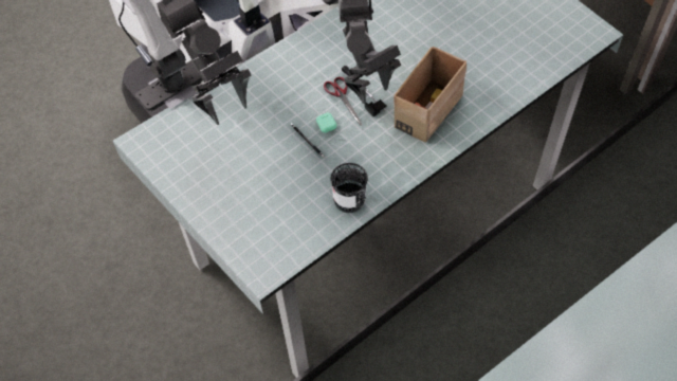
Does a 5.7 cm opening suffice to grasp the black mesh pen holder located at (348, 198) across its width? Yes or no?
Answer: no
How much length does the black mesh pen holder located at (348, 198) have (centimetres)? Leave out the unit.
Answer: 12
What's the depth of the brown cardboard box located at (445, 79) in this frame (centimetres)? Leave out the unit.
Answer: 228
